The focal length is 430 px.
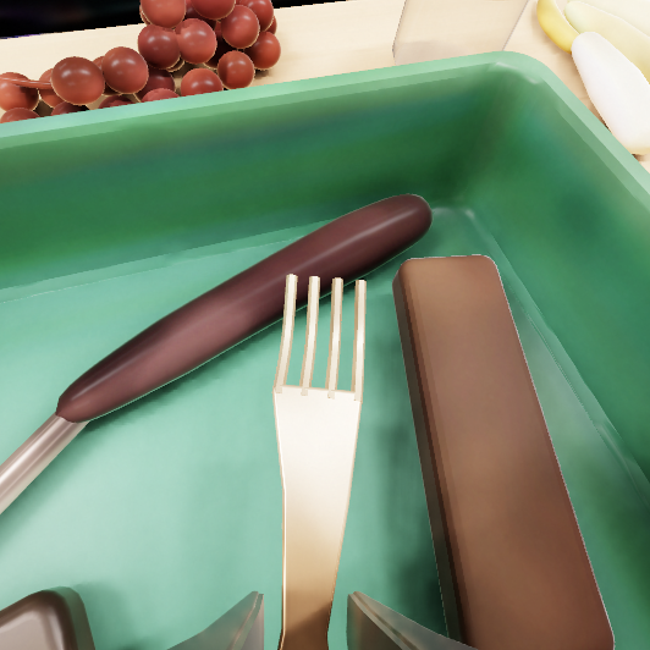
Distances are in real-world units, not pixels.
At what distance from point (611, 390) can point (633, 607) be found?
0.07 meters

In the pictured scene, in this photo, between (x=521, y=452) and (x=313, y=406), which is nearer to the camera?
(x=313, y=406)

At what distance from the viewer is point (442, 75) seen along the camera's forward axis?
166 mm

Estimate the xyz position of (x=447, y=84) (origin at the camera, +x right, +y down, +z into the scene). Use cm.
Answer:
(4.8, -10.1, 17.0)

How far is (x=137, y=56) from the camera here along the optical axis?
0.18m

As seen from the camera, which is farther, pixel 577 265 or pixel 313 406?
pixel 577 265

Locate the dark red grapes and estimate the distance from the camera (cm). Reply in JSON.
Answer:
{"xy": [240, 16], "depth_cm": 20.4}

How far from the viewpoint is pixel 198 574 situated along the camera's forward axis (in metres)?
0.14

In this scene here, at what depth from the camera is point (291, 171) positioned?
0.560 feet

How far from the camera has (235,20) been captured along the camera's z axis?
0.20 meters

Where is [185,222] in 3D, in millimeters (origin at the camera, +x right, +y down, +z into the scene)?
(-60, -44, 169)

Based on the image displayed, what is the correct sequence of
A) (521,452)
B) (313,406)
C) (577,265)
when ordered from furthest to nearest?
(577,265), (521,452), (313,406)

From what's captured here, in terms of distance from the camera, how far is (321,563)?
0.340 ft

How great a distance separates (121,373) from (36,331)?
0.173ft

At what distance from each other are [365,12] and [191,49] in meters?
0.16

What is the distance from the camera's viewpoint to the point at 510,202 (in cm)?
19.4

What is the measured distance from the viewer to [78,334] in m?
0.16

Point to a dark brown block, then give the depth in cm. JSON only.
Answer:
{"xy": [524, 552], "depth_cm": 13.2}

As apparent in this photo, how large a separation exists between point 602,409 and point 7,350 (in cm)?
22.3
